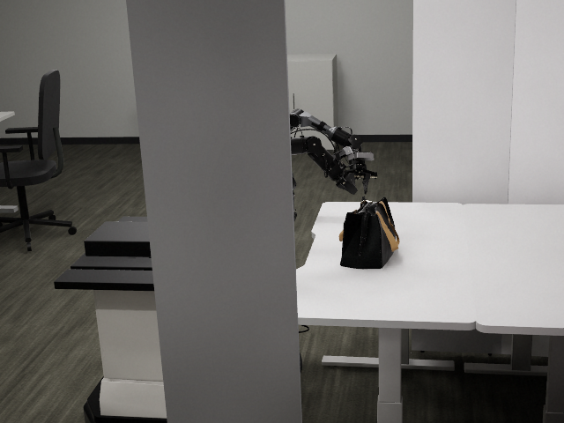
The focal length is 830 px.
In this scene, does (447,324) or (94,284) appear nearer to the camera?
(447,324)

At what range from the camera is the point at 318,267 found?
9.615 ft

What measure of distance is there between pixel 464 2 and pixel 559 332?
152.2cm

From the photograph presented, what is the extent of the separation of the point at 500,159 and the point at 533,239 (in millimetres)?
527

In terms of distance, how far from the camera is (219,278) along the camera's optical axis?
78.76 inches

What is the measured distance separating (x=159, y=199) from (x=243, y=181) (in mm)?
224

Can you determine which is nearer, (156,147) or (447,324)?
(156,147)

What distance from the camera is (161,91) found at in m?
1.796

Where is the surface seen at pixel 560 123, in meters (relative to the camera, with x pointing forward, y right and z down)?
(3.424, 1.145, -0.361)

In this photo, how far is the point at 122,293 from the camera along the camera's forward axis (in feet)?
10.089

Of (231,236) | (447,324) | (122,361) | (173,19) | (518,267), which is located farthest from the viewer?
(122,361)

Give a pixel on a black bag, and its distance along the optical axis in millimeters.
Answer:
[367,247], 2890 millimeters

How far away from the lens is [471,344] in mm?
3805

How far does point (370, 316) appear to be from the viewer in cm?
252.9

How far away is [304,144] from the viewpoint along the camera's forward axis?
273.8 cm

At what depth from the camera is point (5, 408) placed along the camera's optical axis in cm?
355.0

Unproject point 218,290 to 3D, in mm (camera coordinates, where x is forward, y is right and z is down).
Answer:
(2007, -152, 190)

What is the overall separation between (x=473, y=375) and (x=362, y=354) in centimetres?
52.1
